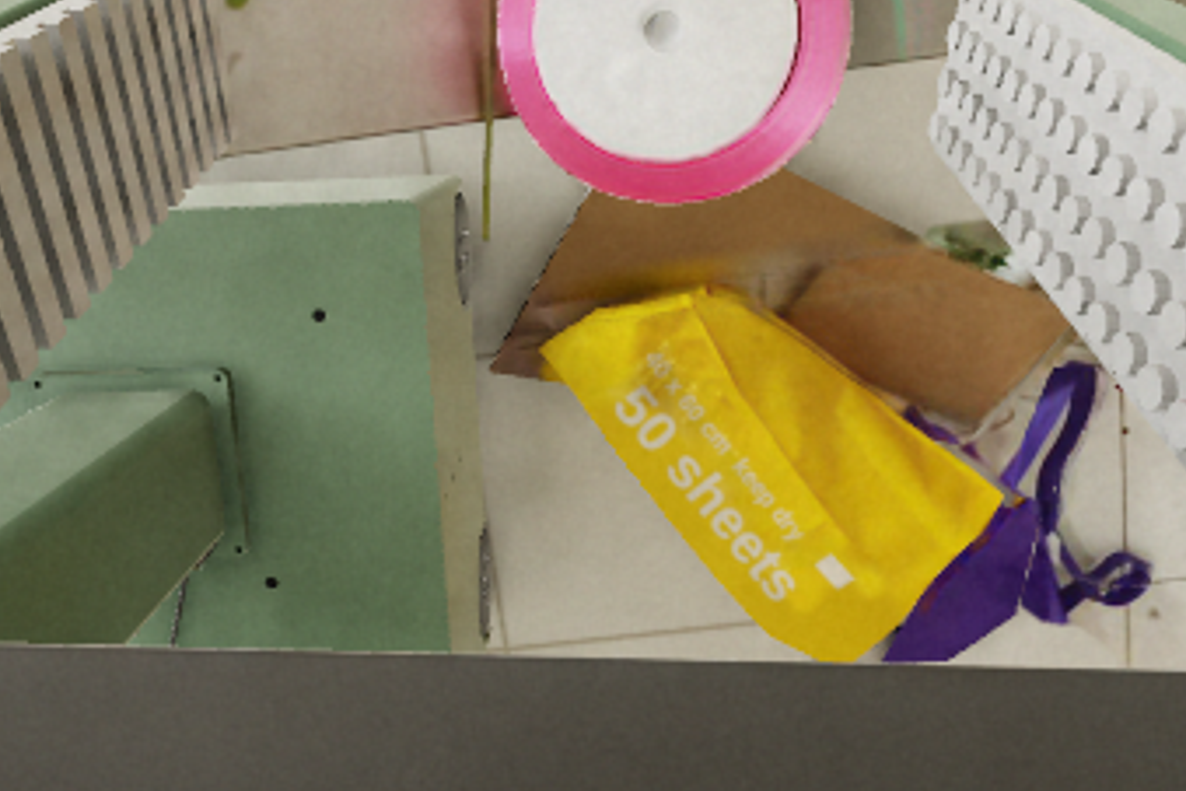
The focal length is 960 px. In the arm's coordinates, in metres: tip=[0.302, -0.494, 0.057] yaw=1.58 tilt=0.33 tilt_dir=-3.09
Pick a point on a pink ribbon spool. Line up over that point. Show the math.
Pink ribbon spool: pixel (725, 43)
Spot straight below the gripper: (593, 53)
Offset right in the image ≈ 0.029 m
Offset up in the image ≈ 0.003 m
Image right, in the arm's axes = (cos(yaw), sin(yaw)) = (cos(1.58), sin(1.58)) = (-0.009, 1.000)
Image up, in the arm's axes = (-sin(yaw), cos(yaw)) = (-1.000, -0.009)
Move = offset right × image right + offset up × image up = 0.029 × (-0.009, 1.000) + 0.003 × (-1.000, -0.009) = (-0.003, 0.029) m
New position = tip + move = (0.302, -0.494) + (-0.003, 0.029) = (0.299, -0.465) m
Distance to move = √((-0.003)² + 0.029²) = 0.029 m
Lined up already (within 0.02 m)? 0.029 ≥ 0.02, so no
